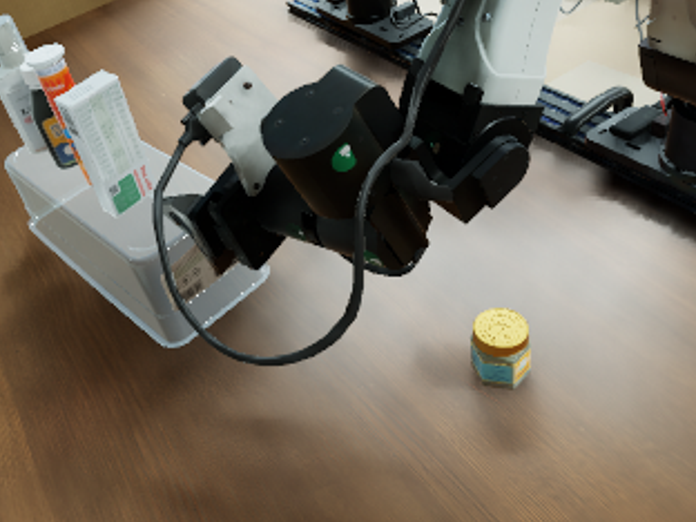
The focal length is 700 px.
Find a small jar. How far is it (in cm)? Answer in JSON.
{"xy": [516, 371], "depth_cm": 52.3}
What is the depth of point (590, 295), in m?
0.587
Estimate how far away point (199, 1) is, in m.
1.265
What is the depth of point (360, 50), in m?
0.993
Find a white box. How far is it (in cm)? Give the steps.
Pixel: (90, 128)
Endpoints: (82, 81), (137, 204)
Apparent size = sqrt((137 - 82)**2 + (204 - 81)**2) = 135 px
Real size ~ 12.4 cm
Distance = focal length * real size / apparent size = 700 * 12.4 / 135 = 64.3 cm
